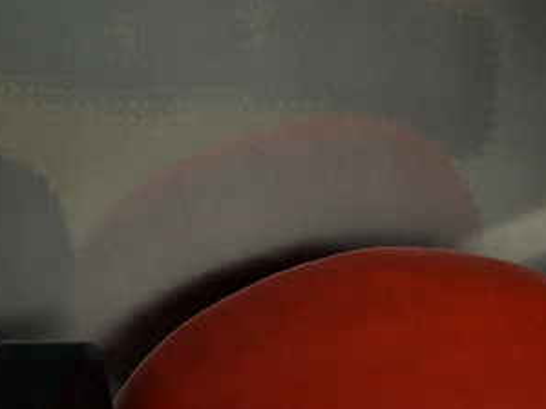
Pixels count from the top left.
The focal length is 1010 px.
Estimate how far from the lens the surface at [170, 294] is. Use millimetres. 98 millimeters
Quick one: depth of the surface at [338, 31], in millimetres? 90 millimeters
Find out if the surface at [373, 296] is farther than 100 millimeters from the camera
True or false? False
